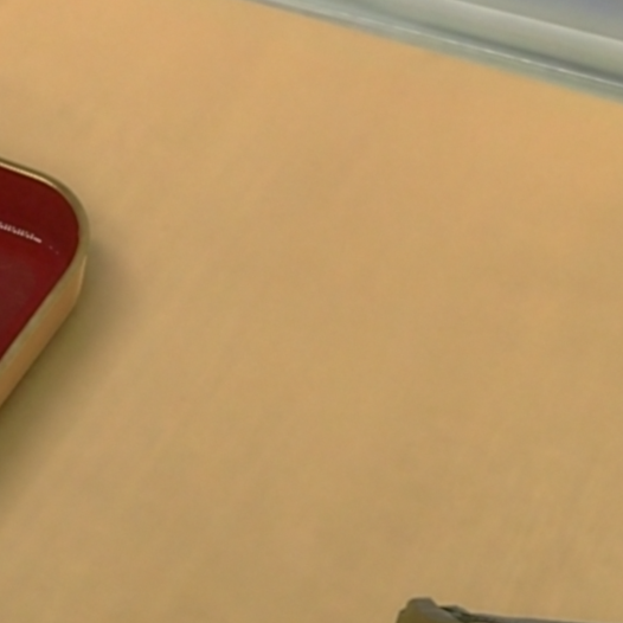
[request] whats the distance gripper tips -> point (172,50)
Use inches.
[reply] approx 13.8 inches
